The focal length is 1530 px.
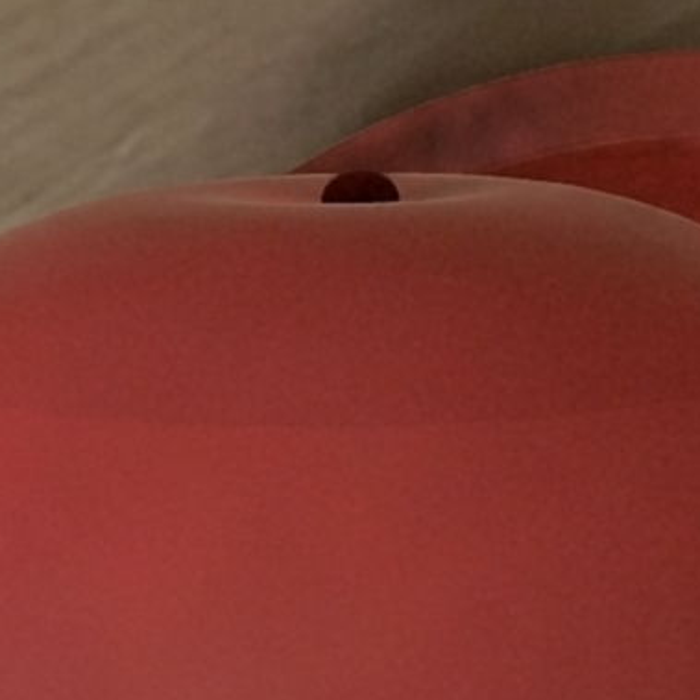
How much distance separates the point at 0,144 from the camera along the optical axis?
21.1 cm

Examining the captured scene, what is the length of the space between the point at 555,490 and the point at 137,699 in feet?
0.056

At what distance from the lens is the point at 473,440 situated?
0.059 meters

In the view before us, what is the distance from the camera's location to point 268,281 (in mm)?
66

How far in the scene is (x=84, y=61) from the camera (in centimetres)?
21.1

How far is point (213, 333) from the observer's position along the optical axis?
6.3cm

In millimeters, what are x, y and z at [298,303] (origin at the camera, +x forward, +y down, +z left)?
(64, -2, 2)

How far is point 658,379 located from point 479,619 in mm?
14

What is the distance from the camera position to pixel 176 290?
0.066 metres

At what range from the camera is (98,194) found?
0.211m

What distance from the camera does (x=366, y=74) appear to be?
0.211 metres

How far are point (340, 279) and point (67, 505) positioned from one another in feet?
0.050

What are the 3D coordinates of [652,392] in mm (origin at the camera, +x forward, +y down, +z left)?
(62, 2, -12)

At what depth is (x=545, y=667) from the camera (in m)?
0.055

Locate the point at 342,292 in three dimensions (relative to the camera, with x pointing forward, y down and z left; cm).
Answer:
(6.5, -0.2, 0.0)

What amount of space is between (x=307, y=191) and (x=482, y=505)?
3.6cm

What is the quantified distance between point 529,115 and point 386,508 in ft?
0.341
